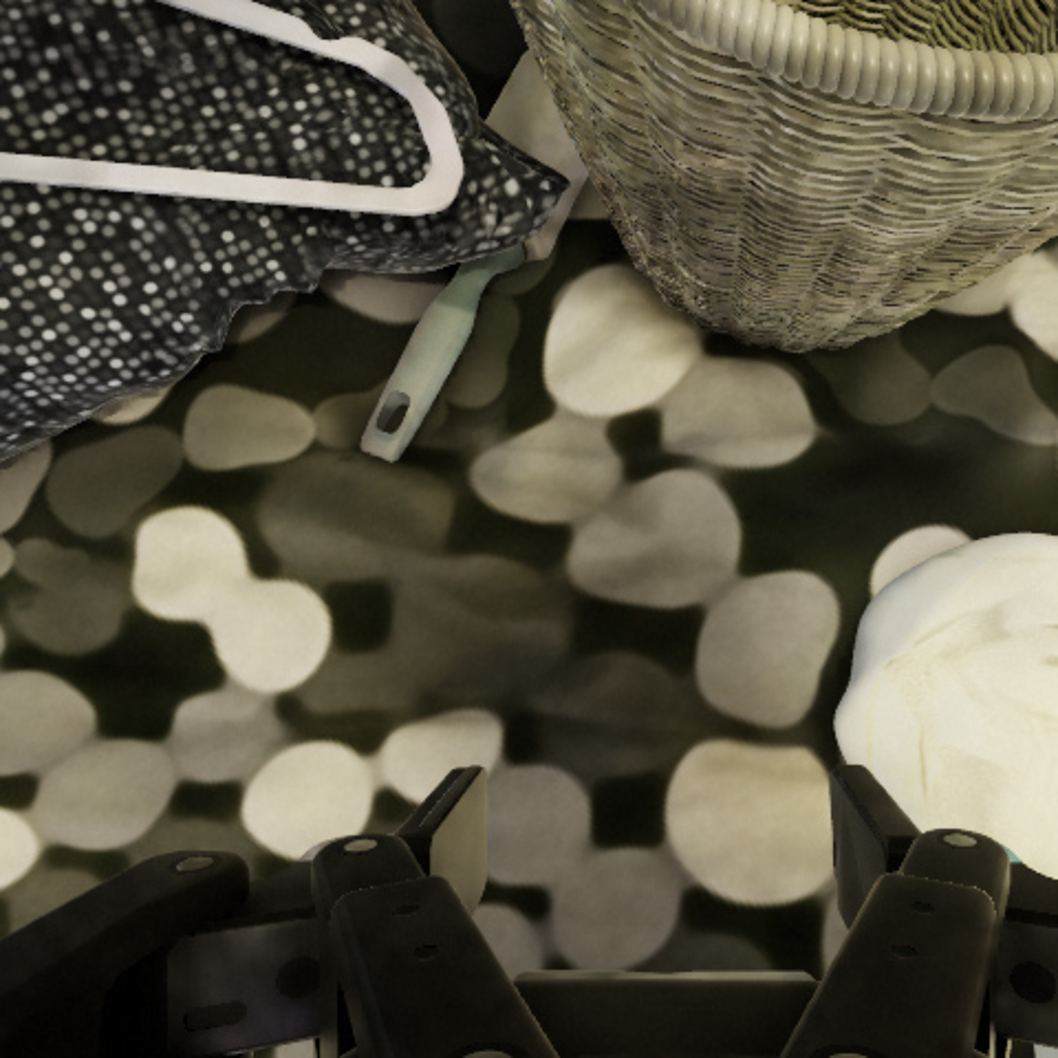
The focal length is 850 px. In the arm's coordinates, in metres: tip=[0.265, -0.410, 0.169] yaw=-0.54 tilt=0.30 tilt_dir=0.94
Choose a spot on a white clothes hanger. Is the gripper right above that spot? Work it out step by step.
White clothes hanger: pixel (428, 113)
Going straight down, the gripper lands at: (645, 788)
Offset right in the image ~ -0.089 m
Offset up in the image ~ 0.261 m
Image right, in the arm's axes = (cos(yaw), sin(yaw)) = (cos(-0.54), sin(-0.54)) = (0.858, -0.514)
Image up, in the arm's axes = (-sin(yaw), cos(yaw)) = (0.514, 0.858)
Move = offset right * image right + offset up * image up = -0.089 * (0.858, -0.514) + 0.261 * (0.514, 0.858) = (0.058, 0.270) m
New position = tip + move = (0.265, -0.410) + (0.058, 0.270) = (0.323, -0.140) m
Distance to move = sqrt(0.058**2 + 0.270**2) = 0.276 m
Lined up (within 0.02 m)? 0.276 >= 0.02, so no
